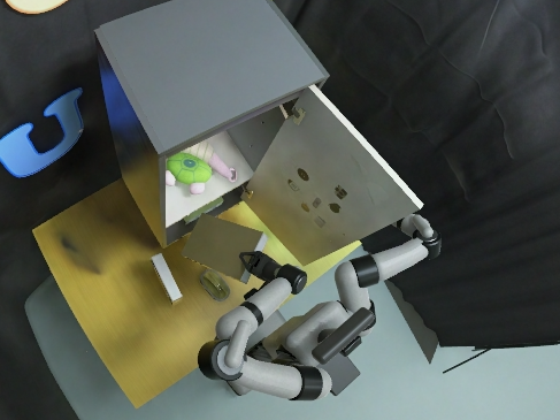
From the lens, the green oval container seen at 214,280 is about 1.49 metres away.
Going straight from the dark grey cabinet seen at 216,78 to the book seen at 216,253 covers 0.61 metres.
From the viewpoint of this photo, the book seen at 216,253 is 1.19 metres away.
The distance from the camera to the spot at 186,307 comes out to 1.49 metres.
Going straight from the spot at 406,322 to the green oval container seen at 214,280 covers 1.61 metres.
Between the dark grey cabinet seen at 216,78 and the spot at 470,45, the more distant from the lens is the spot at 470,45.
Measured point to point, the spot at 398,58 and the spot at 473,247 are 1.01 metres apart.
Of the two, the spot at 197,390 and the spot at 82,281, the farther is the spot at 197,390.
